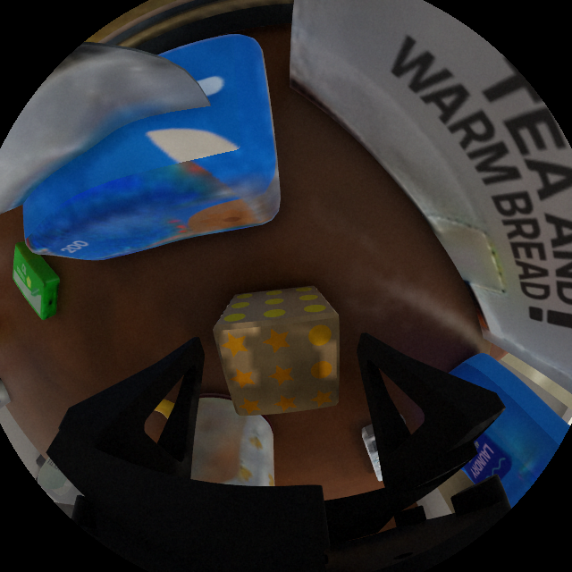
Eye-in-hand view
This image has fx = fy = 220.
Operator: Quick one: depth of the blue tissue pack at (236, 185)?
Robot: roughly 6.2 cm
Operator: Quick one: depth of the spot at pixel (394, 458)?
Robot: roughly 6.3 cm
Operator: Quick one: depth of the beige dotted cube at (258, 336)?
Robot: roughly 8.7 cm
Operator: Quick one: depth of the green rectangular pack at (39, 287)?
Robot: roughly 10.5 cm
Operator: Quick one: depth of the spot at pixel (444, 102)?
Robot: roughly 5.1 cm
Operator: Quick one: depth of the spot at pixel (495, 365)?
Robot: roughly 13.1 cm
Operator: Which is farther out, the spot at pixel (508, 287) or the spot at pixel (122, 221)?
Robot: the spot at pixel (508, 287)
